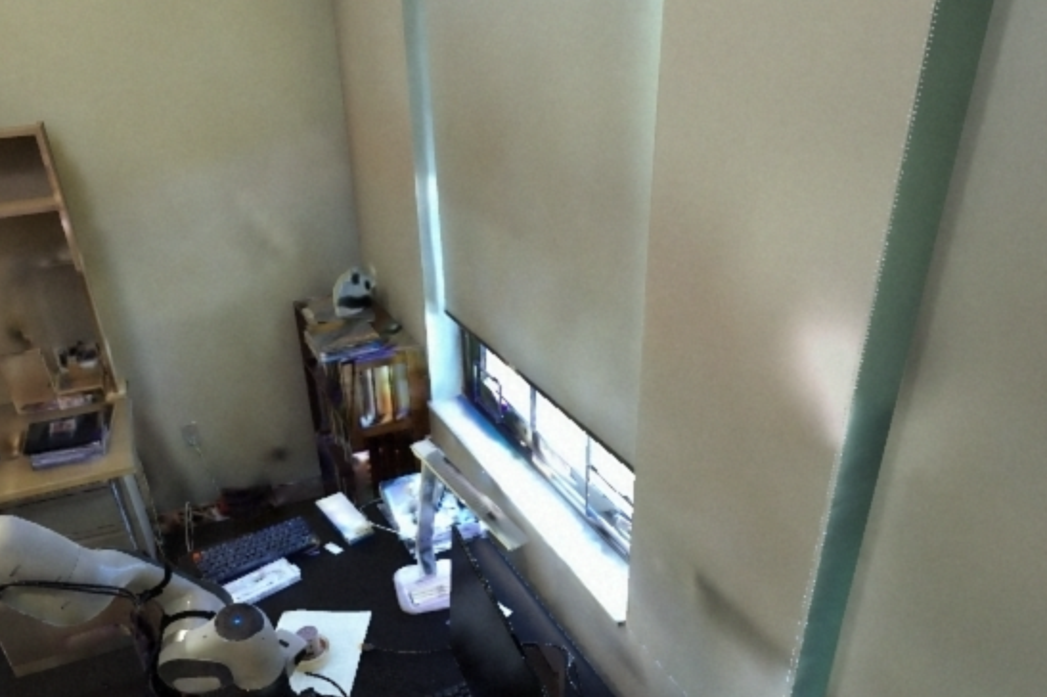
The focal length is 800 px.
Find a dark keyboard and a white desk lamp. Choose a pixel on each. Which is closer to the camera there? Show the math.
Dark keyboard: at (228, 556), depth ≈ 209.8 cm
White desk lamp: at (494, 521), depth ≈ 165.9 cm
Comparison: 165.9 < 209.8
Answer: white desk lamp
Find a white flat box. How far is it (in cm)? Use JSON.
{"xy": [280, 569], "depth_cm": 208.5}
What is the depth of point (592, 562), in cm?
200.8
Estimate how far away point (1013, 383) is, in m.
0.906
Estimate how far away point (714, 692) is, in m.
1.532
